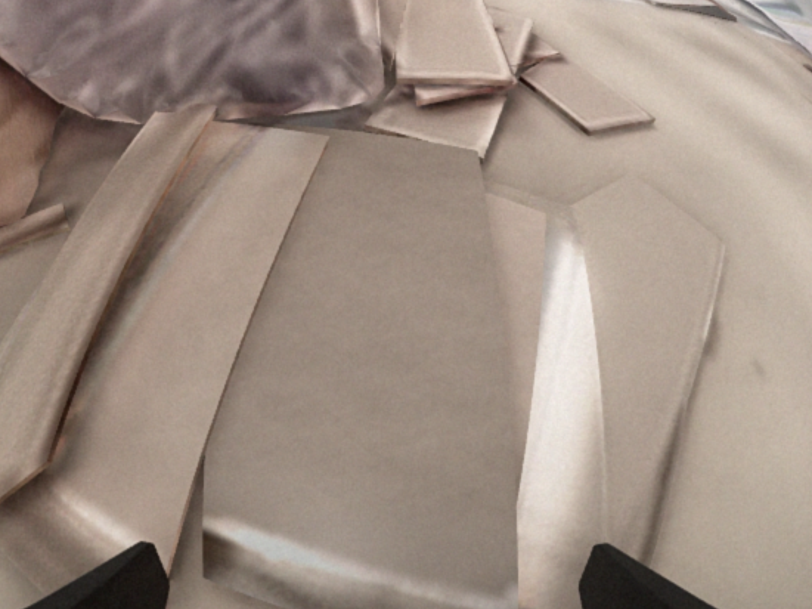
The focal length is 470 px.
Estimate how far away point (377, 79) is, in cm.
19.5
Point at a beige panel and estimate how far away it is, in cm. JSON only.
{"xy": [406, 463], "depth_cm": 11.9}
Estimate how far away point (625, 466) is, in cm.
12.5
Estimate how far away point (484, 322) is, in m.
0.140
